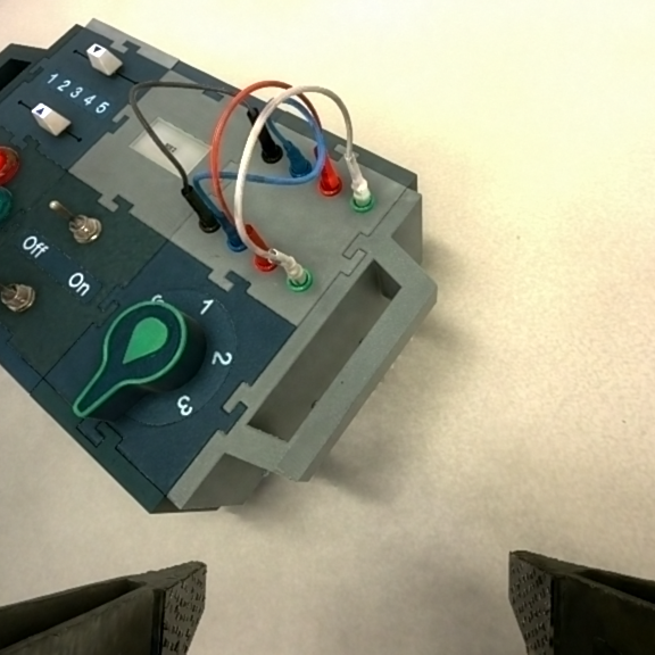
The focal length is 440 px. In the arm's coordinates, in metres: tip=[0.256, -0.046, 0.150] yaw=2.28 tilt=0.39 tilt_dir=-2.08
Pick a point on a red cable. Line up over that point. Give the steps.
Red cable: pixel (229, 216)
Going straight down, the gripper lands at: (399, 533)
Offset right in the image ≈ -0.064 m
Offset up in the image ≈ 0.138 m
Image right, in the arm's axes = (cos(yaw), sin(yaw)) = (cos(2.28), sin(2.28)) = (-0.651, 0.759)
Image up, in the arm's axes = (-sin(yaw), cos(yaw)) = (-0.759, -0.651)
Move = offset right × image right + offset up × image up = -0.064 × (-0.651, 0.759) + 0.138 × (-0.759, -0.651) = (-0.063, -0.138) m
Target = tip + move = (0.256, -0.046) + (-0.063, -0.138) = (0.193, -0.184) m
Length of the move = √((-0.063)² + (-0.138)²) = 0.152 m
Lined up already (within 0.02 m)? 0.152 ≥ 0.02, so no
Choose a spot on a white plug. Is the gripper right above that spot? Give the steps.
White plug: pixel (358, 185)
Going straight down, the gripper lands at: (399, 533)
Offset right in the image ≈ -0.010 m
Offset up in the image ≈ 0.172 m
Image right, in the arm's axes = (cos(yaw), sin(yaw)) = (cos(2.28), sin(2.28)) = (-0.651, 0.759)
Image up, in the arm's axes = (-sin(yaw), cos(yaw)) = (-0.759, -0.651)
Move = offset right × image right + offset up × image up = -0.010 × (-0.651, 0.759) + 0.172 × (-0.759, -0.651) = (-0.124, -0.120) m
Target = tip + move = (0.256, -0.046) + (-0.124, -0.120) = (0.132, -0.166) m
Length of the move = √((-0.124)² + (-0.120)²) = 0.173 m
Lined up (within 0.02 m)? 0.173 ≥ 0.02, so no
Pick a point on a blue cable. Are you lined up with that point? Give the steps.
Blue cable: pixel (316, 127)
Going straight down, the gripper lands at: (399, 533)
Offset right in the image ≈ -0.025 m
Offset up in the image ≈ 0.178 m
Image right, in the arm's axes = (cos(yaw), sin(yaw)) = (cos(2.28), sin(2.28)) = (-0.651, 0.759)
Image up, in the arm's axes = (-sin(yaw), cos(yaw)) = (-0.759, -0.651)
Move = offset right × image right + offset up × image up = -0.025 × (-0.651, 0.759) + 0.178 × (-0.759, -0.651) = (-0.119, -0.135) m
Target = tip + move = (0.256, -0.046) + (-0.119, -0.135) = (0.137, -0.181) m
Length of the move = √((-0.119)² + (-0.135)²) = 0.180 m
Lined up (within 0.02 m)? 0.180 ≥ 0.02, so no
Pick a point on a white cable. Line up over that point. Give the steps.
White cable: pixel (262, 116)
Going straight down, the gripper lands at: (399, 533)
Offset right in the image ≈ -0.036 m
Offset up in the image ≈ 0.151 m
Image right, in the arm's axes = (cos(yaw), sin(yaw)) = (cos(2.28), sin(2.28)) = (-0.651, 0.759)
Image up, in the arm's axes = (-sin(yaw), cos(yaw)) = (-0.759, -0.651)
Move = offset right × image right + offset up × image up = -0.036 × (-0.651, 0.759) + 0.151 × (-0.759, -0.651) = (-0.091, -0.126) m
Target = tip + move = (0.256, -0.046) + (-0.091, -0.126) = (0.165, -0.172) m
Length of the move = √((-0.091)² + (-0.126)²) = 0.155 m
Lined up already (within 0.02 m)? 0.155 ≥ 0.02, so no
